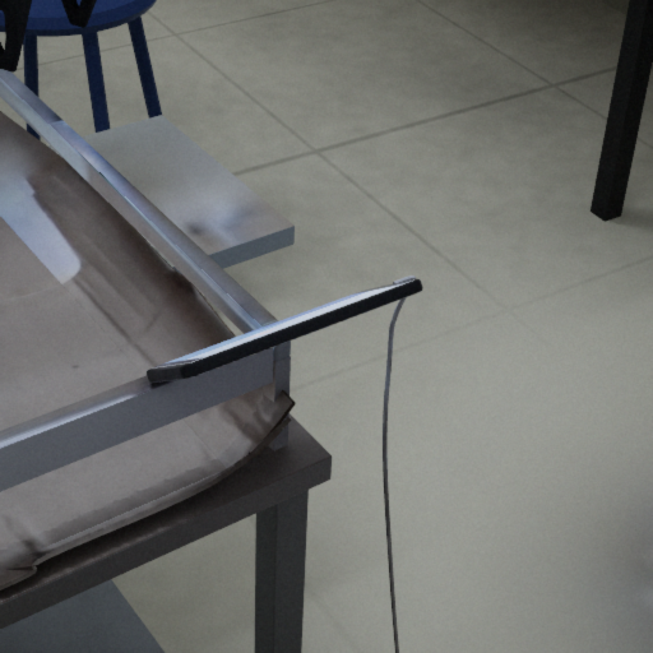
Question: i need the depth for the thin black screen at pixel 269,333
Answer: 0.77 m.

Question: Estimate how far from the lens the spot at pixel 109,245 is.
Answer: 1.05 m.

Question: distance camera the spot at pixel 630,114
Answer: 2.30 m.

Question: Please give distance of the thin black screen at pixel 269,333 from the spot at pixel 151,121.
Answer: 0.61 m.

